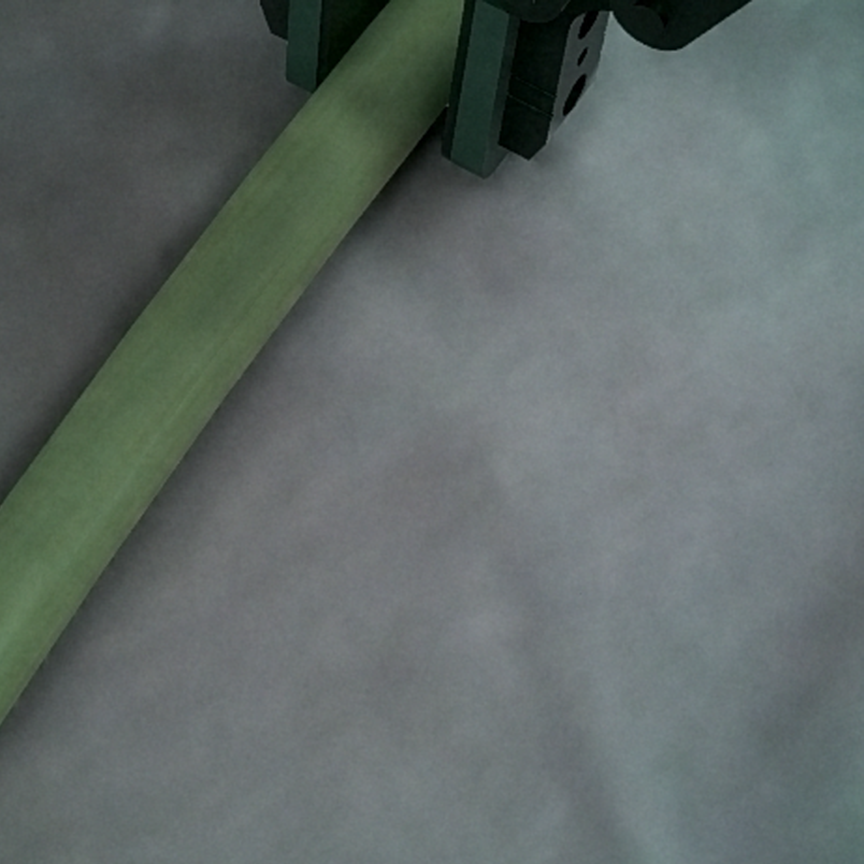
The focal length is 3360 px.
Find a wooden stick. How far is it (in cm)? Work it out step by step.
Pixel: (316, 163)
Edge pixels: (133, 323), (227, 392)
Span in pixels = sqrt((227 - 133)**2 + (392 - 323)**2) = 117 px
Real span ~ 1.5 cm
Distance = focal length * real span / span in pixels = 3360 * 1.5 / 117 = 43.1 cm
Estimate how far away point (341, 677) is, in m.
0.428
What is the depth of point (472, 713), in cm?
42.5
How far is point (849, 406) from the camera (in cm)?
45.2
